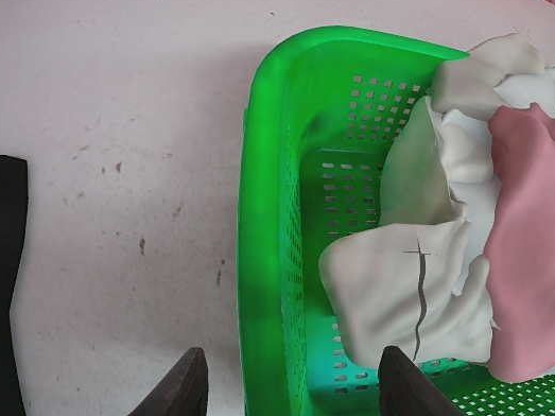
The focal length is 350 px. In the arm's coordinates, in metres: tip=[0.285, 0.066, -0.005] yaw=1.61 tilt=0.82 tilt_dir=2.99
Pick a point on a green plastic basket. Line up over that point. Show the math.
Green plastic basket: at (313, 105)
Where the gripper would land: (281, 358)
Gap right in the picture ~ 0.030 m
Gap up in the picture ~ 0.144 m
Picture right, in the arm's axes = (cos(yaw), sin(yaw)) = (cos(1.61), sin(1.61)) = (-0.039, 0.999)
Picture up, in the arm's axes = (-sin(yaw), cos(yaw)) = (-0.999, -0.039)
Move = gap right * picture right + gap up * picture up = 0.030 * (-0.039, 0.999) + 0.144 * (-0.999, -0.039) = (-0.145, 0.024) m
New position = tip + move = (0.285, 0.066) + (-0.145, 0.024) = (0.140, 0.090) m
Distance to move = sqrt((-0.145)**2 + 0.024**2) = 0.147 m
Lined up before the move (within 0.02 m)? 0.147 >= 0.02, so no
